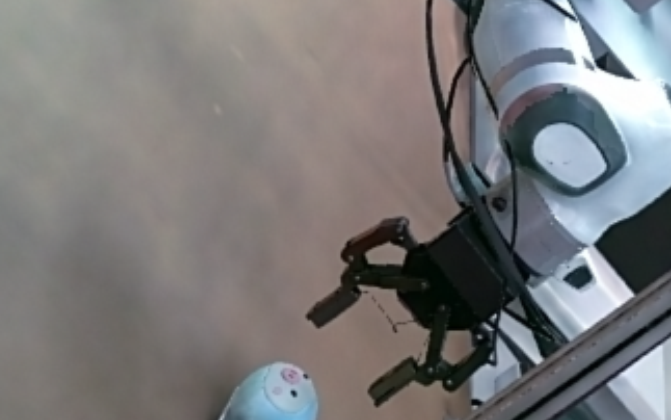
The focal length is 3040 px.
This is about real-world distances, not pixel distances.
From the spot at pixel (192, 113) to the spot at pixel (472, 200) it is 78cm.
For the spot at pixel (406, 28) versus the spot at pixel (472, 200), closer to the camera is the spot at pixel (472, 200).
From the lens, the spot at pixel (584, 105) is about 241cm away.
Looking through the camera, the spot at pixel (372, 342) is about 305cm away.
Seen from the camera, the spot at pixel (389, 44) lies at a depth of 374cm.
